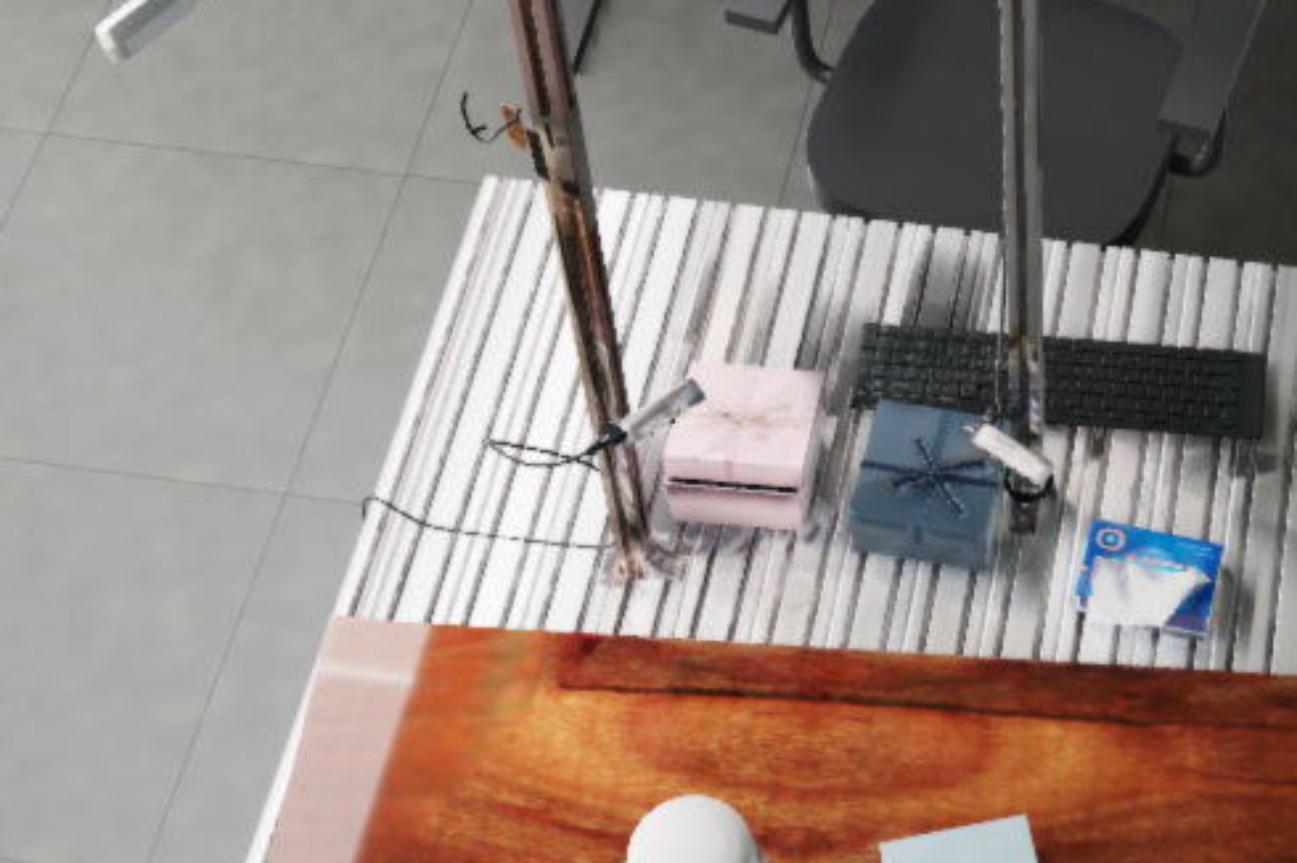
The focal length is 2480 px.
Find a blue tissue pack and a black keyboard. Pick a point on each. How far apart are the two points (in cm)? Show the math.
Blue tissue pack: pixel (1176, 567), depth ≈ 258.9 cm
Black keyboard: pixel (1086, 382), depth ≈ 275.1 cm
Offset across the image ≈ 21.3 cm
Depth offset = 275.1 - 258.9 = 16.2 cm
Total distance = √(offset across the image² + depth offset²) = √(21.3² + 16.2²) = 26.8 cm
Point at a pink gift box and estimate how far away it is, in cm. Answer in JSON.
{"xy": [782, 424], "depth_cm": 263.9}
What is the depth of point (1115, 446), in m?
2.728
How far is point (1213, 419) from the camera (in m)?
2.724
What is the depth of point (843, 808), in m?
2.487
